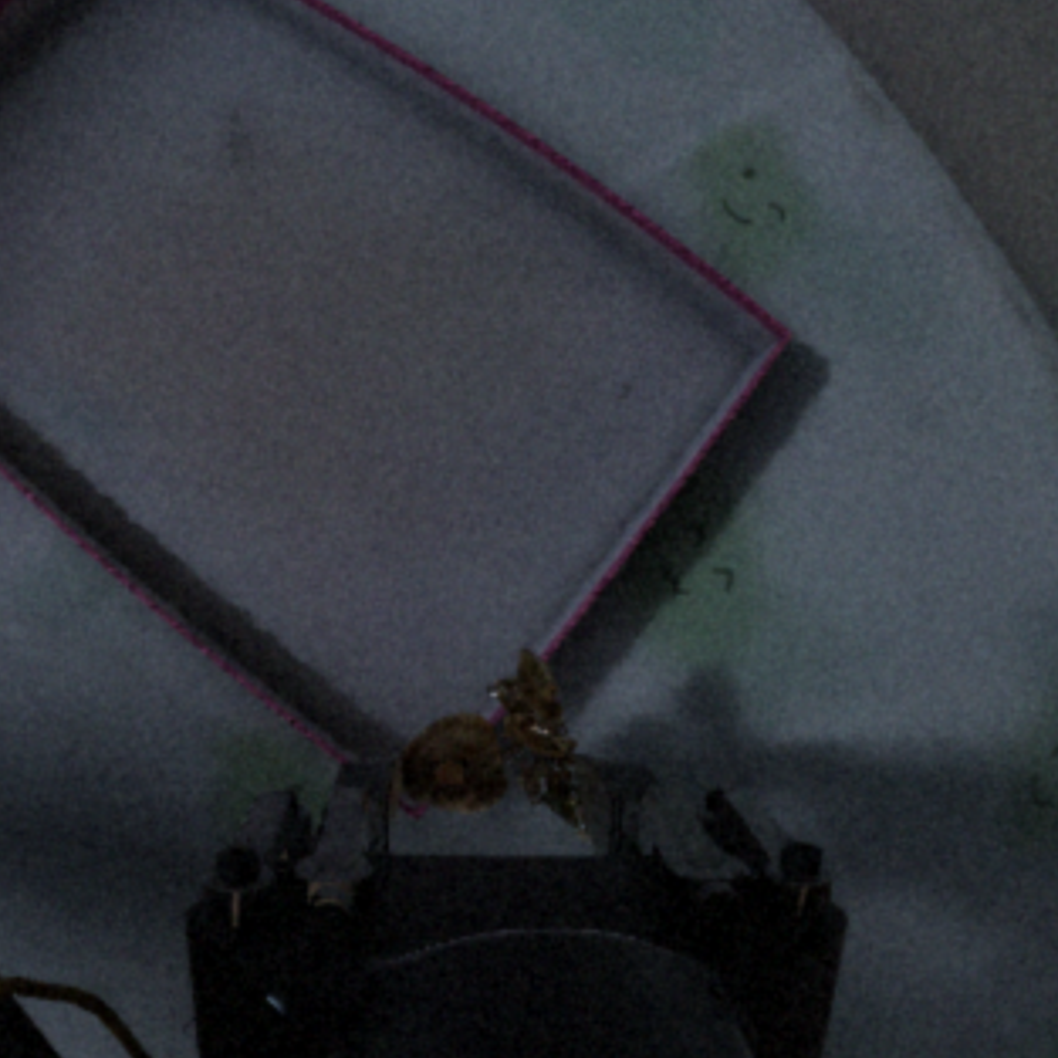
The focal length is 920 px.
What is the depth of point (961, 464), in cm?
30.6
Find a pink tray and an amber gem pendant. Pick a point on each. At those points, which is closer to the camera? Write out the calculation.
Pink tray: pixel (299, 434), depth: about 29.9 cm
Amber gem pendant: pixel (471, 755), depth: about 22.4 cm
Comparison: 22.4 < 29.9
Closer: amber gem pendant
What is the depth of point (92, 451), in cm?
29.8
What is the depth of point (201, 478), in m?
0.298
